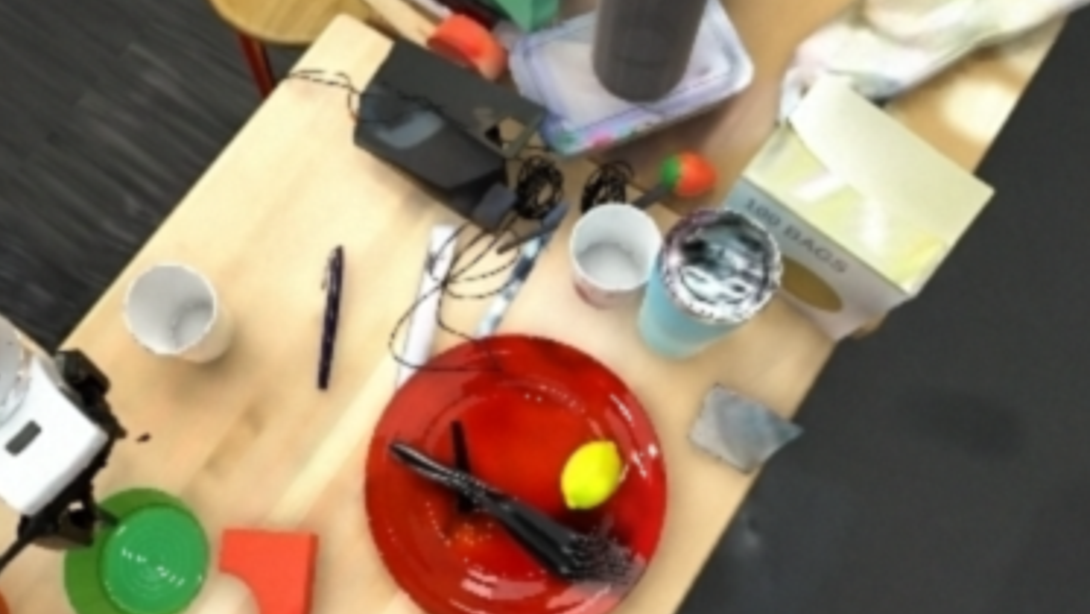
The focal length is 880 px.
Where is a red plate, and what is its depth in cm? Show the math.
Pixel: (428, 536)
Edges: (365, 488), (666, 488)
Span in pixels = 666 − 365 = 301 px
Actual span ≈ 26.0 cm
Distance = focal length × actual span / span in pixels = 880 × 26.0 / 301 = 76.0 cm
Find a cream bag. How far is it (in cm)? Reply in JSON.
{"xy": [939, 21], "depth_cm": 85.0}
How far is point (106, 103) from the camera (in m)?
2.015
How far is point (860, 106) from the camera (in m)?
0.700
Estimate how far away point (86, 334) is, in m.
0.836
